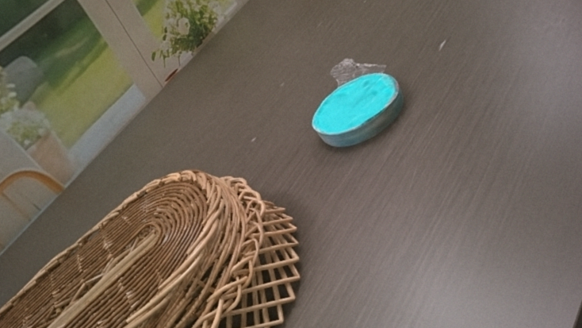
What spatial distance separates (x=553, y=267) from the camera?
289 millimetres

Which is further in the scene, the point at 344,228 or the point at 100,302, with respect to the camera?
the point at 344,228

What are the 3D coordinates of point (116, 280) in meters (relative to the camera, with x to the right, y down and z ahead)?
(-0.127, 0.085, 0.383)

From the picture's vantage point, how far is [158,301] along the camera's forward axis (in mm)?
329

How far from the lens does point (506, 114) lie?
40.0 centimetres

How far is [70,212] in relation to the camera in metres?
0.726

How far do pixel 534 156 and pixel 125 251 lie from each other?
0.308m

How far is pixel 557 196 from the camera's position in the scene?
0.322m

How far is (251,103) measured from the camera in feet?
2.199

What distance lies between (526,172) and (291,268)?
0.177 metres

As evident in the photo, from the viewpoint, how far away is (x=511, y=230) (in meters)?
0.321

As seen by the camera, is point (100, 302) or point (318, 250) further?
point (318, 250)

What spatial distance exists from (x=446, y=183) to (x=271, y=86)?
346 mm

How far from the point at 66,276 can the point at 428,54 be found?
15.43 inches

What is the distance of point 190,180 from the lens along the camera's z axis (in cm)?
42.8

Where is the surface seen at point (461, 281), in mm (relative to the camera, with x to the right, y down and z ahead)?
(102, 70, 314)
